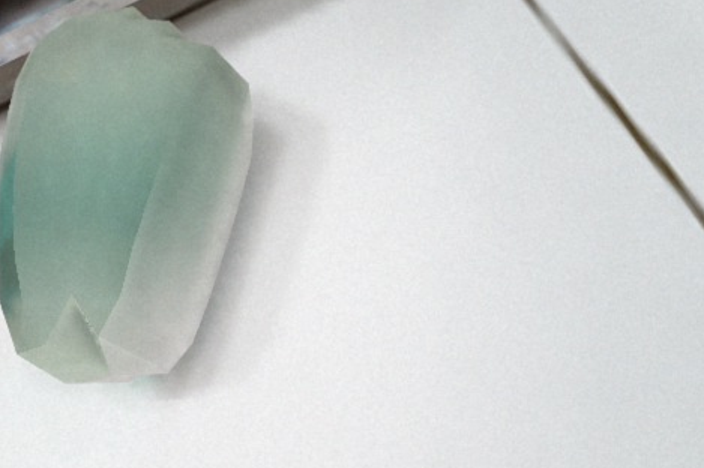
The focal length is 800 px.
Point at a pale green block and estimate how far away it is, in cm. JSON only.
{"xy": [159, 153], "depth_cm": 29.4}
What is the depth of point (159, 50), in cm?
30.6
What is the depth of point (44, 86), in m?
0.303
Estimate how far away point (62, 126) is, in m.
0.293
